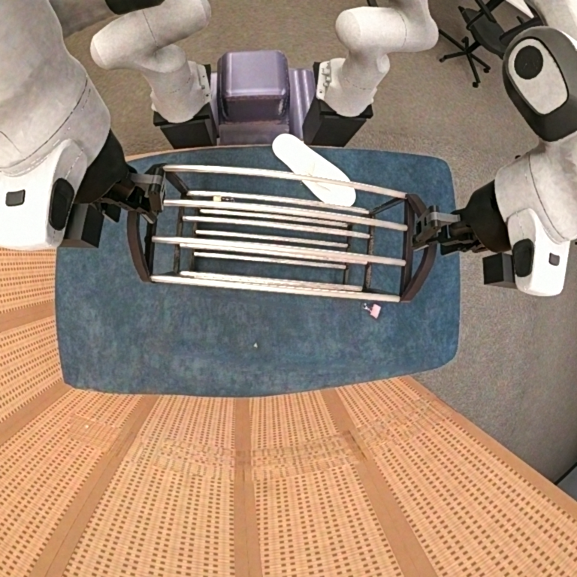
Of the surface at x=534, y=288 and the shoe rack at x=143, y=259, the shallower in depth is the surface at x=534, y=288.
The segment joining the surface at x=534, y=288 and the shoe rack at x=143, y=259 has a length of 44 centimeters.
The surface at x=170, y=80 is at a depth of 49 centimeters.
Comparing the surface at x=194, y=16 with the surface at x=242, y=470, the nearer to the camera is the surface at x=194, y=16.
